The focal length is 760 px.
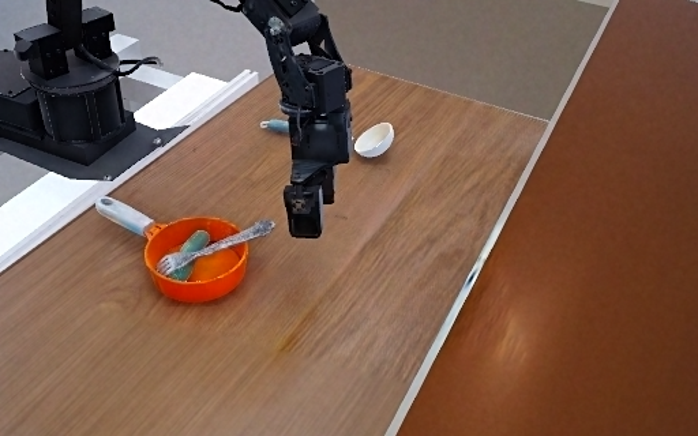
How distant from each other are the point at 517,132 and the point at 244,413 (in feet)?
1.629

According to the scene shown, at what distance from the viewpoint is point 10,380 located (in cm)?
59.7

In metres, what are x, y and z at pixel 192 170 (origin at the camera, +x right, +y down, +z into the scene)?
(-0.169, -0.051, 0.823)

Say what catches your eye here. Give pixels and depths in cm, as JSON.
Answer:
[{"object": "white ladle", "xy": [381, 135], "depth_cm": 86.6}, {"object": "grey fork", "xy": [256, 229], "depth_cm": 69.7}, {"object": "green cucumber", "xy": [198, 241], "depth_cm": 70.4}]

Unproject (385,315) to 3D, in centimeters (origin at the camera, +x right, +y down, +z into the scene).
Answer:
(3.2, 8.5, 66.6)

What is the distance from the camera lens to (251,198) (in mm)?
789

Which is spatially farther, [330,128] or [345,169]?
[345,169]

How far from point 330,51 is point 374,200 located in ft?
0.774

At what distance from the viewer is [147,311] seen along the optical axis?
0.660 metres

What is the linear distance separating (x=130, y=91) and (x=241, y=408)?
66.1 centimetres

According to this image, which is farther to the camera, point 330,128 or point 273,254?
point 273,254

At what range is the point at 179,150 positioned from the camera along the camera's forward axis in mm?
852

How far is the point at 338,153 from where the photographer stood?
0.608 m

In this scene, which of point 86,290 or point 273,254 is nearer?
point 86,290

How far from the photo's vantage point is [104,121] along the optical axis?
83.6 cm

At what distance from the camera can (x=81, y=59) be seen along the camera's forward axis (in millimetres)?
832

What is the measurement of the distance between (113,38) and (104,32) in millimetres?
290

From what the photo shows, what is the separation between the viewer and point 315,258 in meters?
0.721
